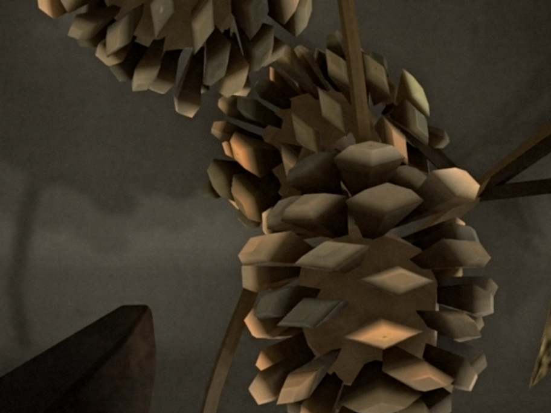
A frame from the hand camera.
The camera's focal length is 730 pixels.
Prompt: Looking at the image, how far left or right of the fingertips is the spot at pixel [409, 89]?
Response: Right 1.5cm

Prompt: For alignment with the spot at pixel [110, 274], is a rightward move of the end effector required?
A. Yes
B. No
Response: B.

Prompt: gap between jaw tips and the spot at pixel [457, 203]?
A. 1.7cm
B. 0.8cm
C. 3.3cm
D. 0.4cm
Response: C.

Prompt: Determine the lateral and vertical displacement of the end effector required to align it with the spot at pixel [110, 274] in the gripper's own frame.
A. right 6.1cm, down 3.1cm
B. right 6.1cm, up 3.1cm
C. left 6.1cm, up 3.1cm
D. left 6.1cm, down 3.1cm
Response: D.

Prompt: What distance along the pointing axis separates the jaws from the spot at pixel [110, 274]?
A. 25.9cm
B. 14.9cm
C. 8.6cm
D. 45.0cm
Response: C.

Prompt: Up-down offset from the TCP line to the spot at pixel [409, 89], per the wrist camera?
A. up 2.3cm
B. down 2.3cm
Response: A.

